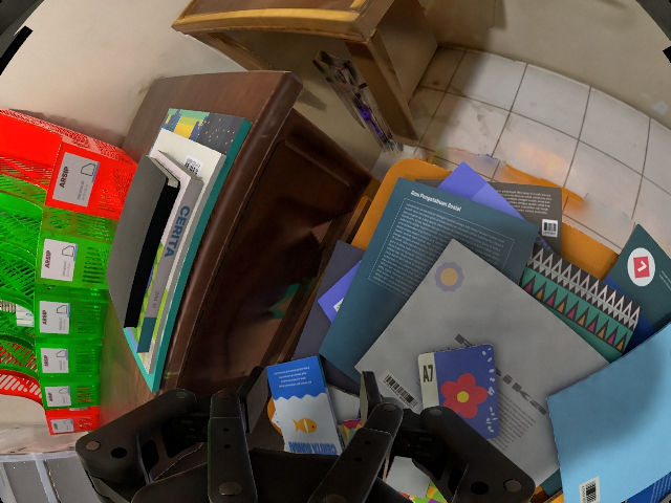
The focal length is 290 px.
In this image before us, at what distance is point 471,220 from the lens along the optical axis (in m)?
0.27

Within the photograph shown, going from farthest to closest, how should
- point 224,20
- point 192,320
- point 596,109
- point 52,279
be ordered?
1. point 596,109
2. point 224,20
3. point 52,279
4. point 192,320

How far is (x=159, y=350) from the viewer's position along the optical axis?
215mm

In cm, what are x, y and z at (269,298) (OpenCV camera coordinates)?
(-8.1, 5.8, 34.6)

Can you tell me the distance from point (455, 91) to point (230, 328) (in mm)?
1211

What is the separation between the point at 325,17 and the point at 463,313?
0.34m

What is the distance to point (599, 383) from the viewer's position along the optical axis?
161 millimetres

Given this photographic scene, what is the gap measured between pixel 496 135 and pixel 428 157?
0.29 m

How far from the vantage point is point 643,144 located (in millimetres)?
571

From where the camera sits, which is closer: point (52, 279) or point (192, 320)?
point (192, 320)

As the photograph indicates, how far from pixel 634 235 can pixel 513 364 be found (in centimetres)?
19.5

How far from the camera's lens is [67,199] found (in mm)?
244

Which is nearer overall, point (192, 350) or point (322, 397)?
point (192, 350)

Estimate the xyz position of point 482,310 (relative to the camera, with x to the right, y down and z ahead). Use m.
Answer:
(0.139, 0.056, 0.244)

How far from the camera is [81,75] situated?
1.022 feet

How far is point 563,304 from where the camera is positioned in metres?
0.21

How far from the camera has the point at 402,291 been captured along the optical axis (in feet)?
1.00

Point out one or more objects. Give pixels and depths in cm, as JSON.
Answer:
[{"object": "green basket", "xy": [49, 309], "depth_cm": 26.3}, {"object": "black notebook", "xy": [141, 234], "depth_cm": 19.2}, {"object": "red basket", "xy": [34, 141], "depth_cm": 28.8}]
